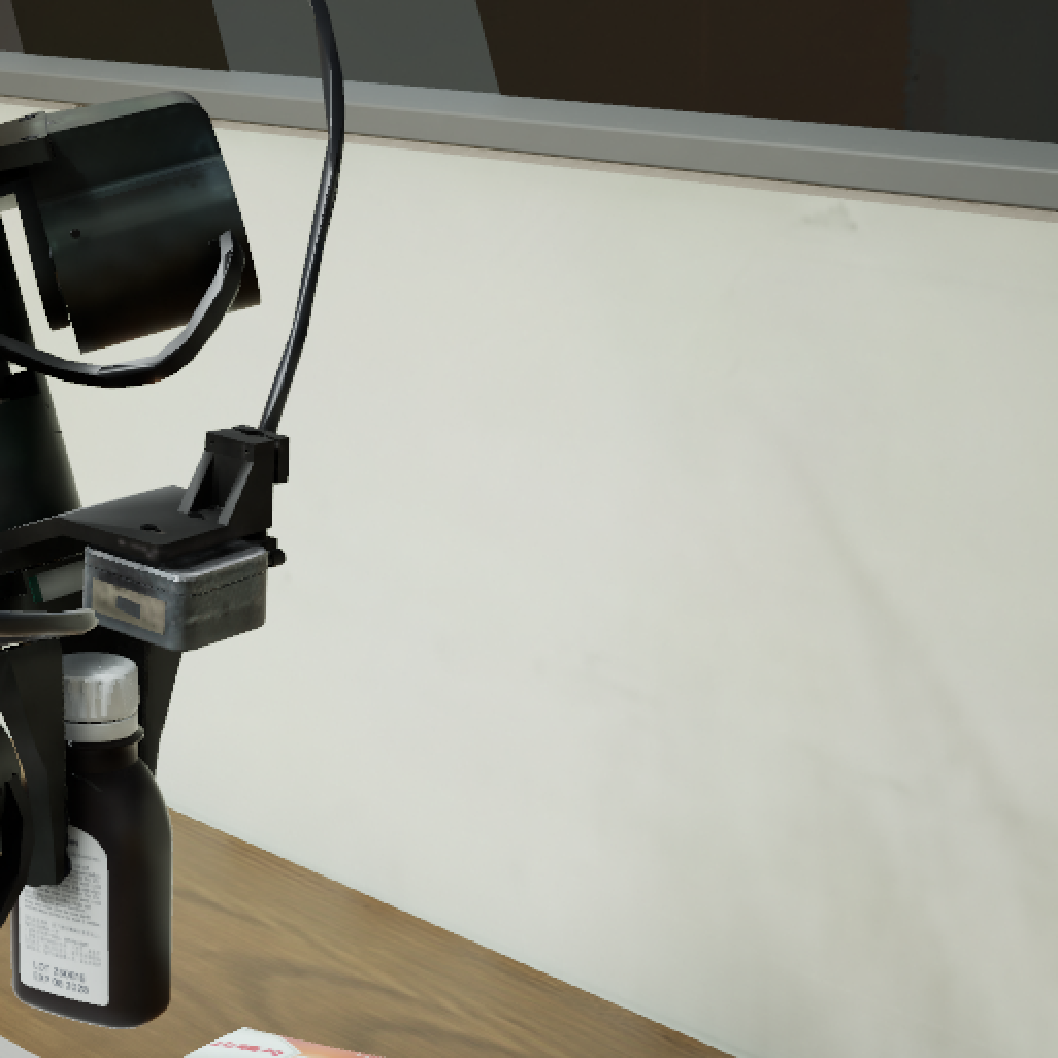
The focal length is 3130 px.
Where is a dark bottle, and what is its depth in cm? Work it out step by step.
Pixel: (124, 900)
Opposite edges: (91, 742), (91, 1025)
Apparent size = 1025 − 742 = 283 px
Physical size ≈ 8.9 cm
Distance = focal length × physical size / apparent size = 3130 × 8.9 / 283 = 98.4 cm
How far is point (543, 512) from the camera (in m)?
1.366
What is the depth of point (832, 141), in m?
1.203
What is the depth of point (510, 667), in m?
1.400
